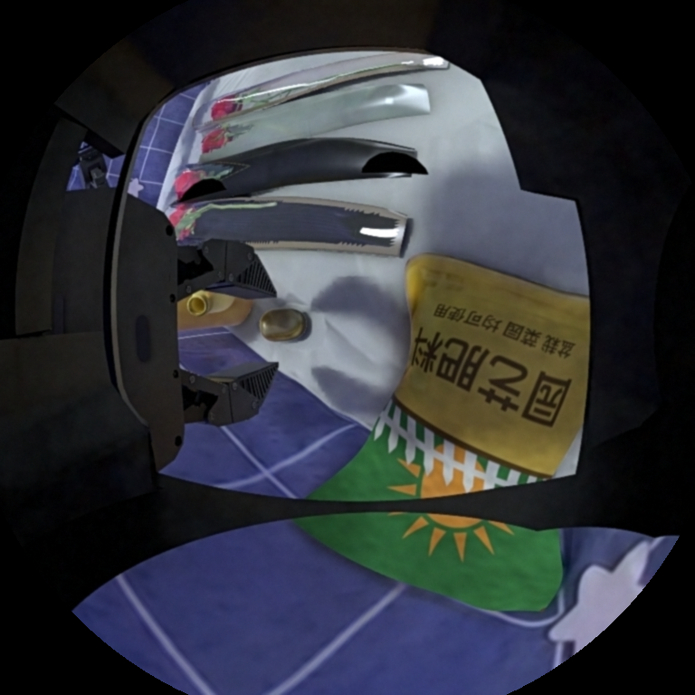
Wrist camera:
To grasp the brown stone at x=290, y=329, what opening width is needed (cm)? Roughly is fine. 3 centimeters
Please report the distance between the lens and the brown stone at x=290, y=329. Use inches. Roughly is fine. 9 inches
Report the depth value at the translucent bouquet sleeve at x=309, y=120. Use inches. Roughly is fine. 8 inches
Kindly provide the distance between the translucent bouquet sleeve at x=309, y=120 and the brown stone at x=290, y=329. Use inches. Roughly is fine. 9 inches
